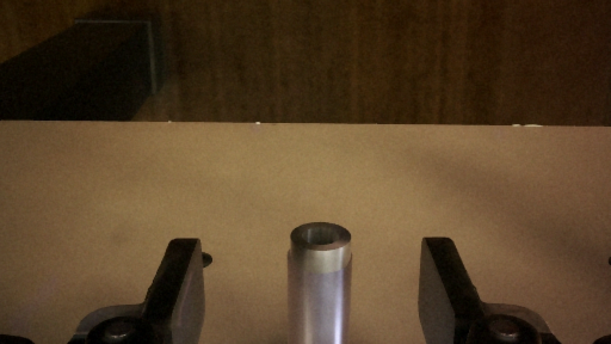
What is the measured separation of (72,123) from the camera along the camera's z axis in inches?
16.22

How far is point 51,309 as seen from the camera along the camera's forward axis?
0.738ft

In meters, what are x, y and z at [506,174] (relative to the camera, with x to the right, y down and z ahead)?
(0.104, 0.002, 0.339)

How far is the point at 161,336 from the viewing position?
4.74 inches

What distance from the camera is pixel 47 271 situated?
248 mm

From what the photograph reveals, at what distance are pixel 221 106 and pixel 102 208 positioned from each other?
71.2 cm

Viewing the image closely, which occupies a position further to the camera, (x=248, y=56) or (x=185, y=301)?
(x=248, y=56)

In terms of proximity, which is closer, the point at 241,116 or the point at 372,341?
the point at 372,341

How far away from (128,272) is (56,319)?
34 mm

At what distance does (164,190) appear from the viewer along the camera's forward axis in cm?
31.8

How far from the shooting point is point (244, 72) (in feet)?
3.213

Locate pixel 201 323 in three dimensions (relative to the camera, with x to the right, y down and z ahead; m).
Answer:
(-0.025, 0.036, 0.155)

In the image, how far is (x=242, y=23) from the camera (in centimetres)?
95.1

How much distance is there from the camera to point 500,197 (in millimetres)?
313

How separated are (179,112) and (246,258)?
77.7 cm

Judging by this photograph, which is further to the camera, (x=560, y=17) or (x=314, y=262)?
(x=560, y=17)

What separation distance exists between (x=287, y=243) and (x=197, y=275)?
0.397ft

